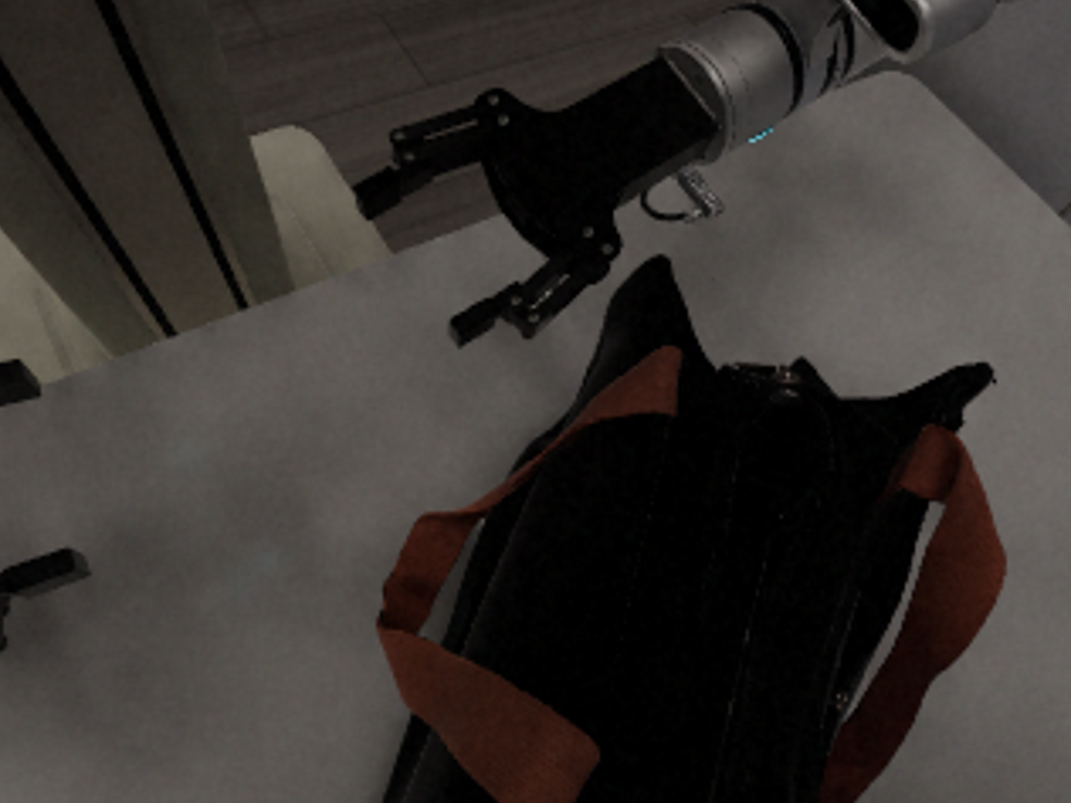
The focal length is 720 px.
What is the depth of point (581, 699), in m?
0.197
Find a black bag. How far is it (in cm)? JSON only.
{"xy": [696, 462], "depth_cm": 23.2}
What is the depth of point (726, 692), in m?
0.367
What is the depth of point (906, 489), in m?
0.229
